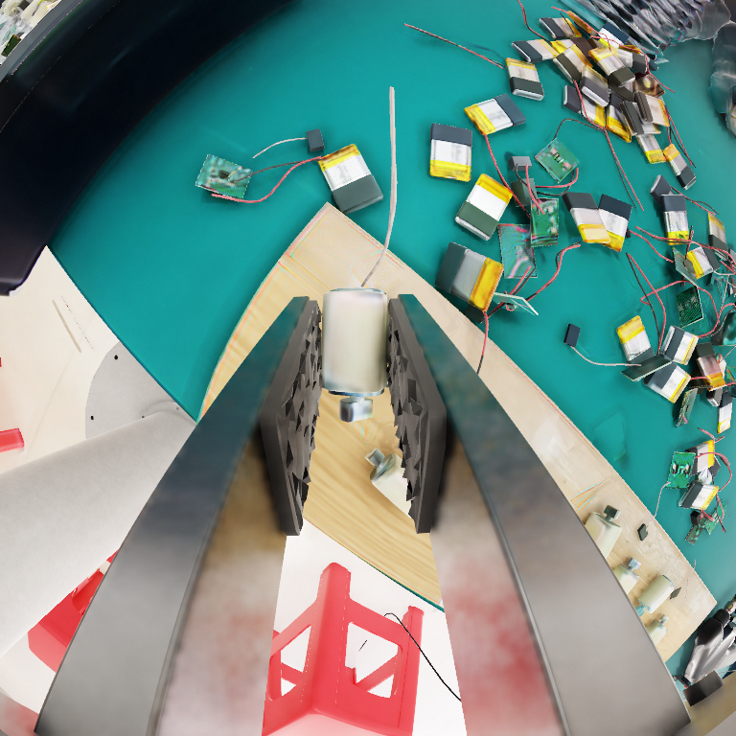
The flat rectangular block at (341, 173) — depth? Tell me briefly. Maybe 0.153 m.
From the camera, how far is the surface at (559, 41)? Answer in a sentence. It's roughly 0.147 m from the lens.
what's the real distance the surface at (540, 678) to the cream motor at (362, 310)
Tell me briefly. roughly 0.077 m
